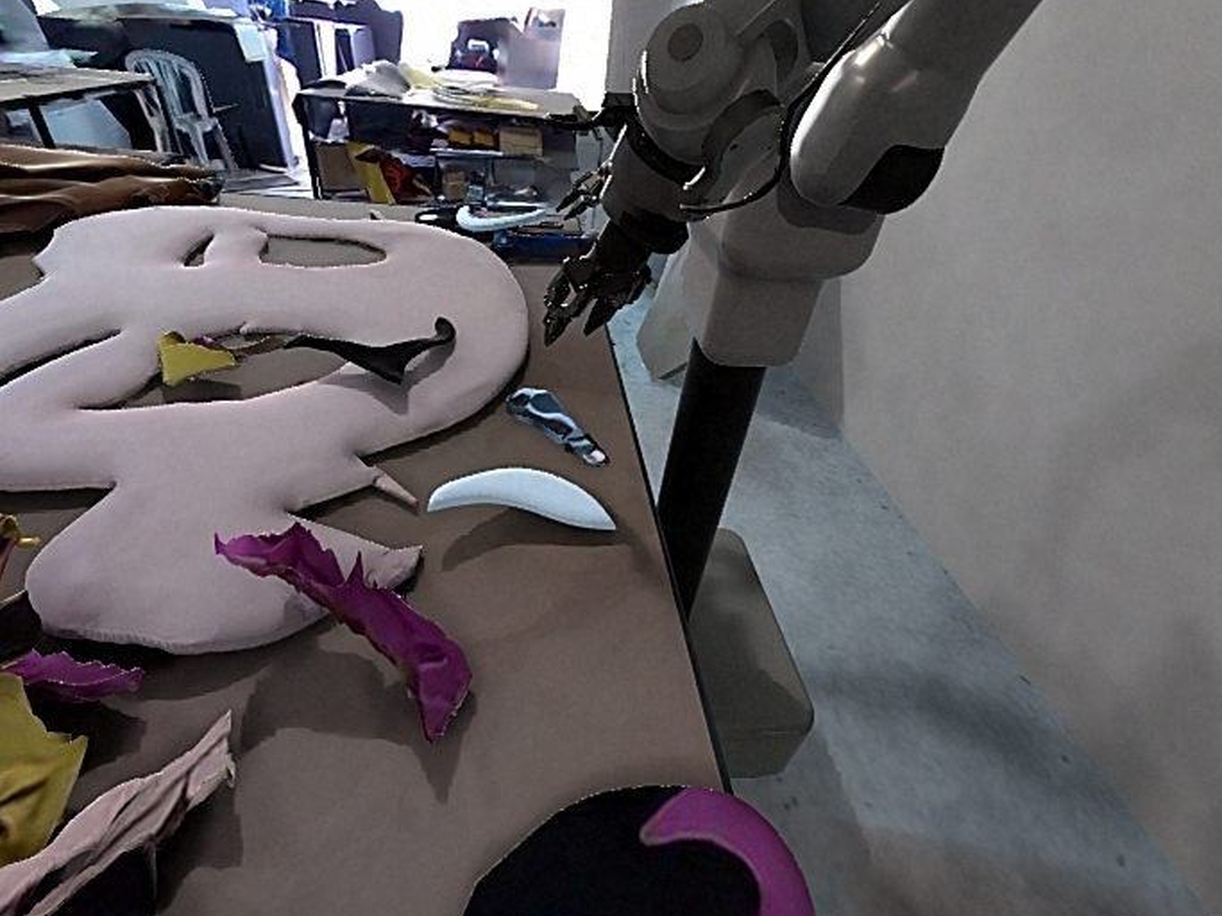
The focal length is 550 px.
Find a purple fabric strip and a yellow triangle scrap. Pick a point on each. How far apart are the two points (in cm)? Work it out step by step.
Purple fabric strip: at (312, 571), depth ≈ 40.2 cm
Yellow triangle scrap: at (174, 365), depth ≈ 62.9 cm
Difference in the image plane ≈ 32.3 cm
Depth difference = 62.9 - 40.2 = 22.7 cm
Distance = √(difference in the image plane² + depth difference²) = √(32.3² + 22.7²) = 39.5 cm
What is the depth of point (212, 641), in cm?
38.3
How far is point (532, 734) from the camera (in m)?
0.38
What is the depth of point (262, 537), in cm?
40.8
